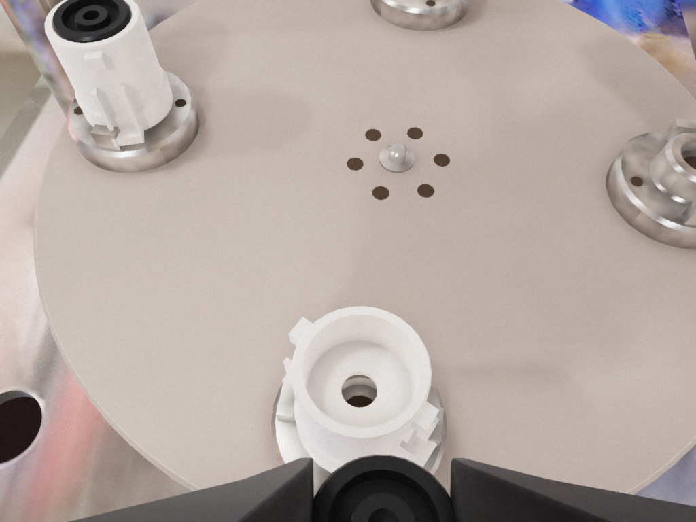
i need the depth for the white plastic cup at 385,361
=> around 0.153 m
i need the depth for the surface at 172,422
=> around 0.182 m
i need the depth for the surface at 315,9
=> around 0.298 m
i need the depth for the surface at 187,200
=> around 0.229 m
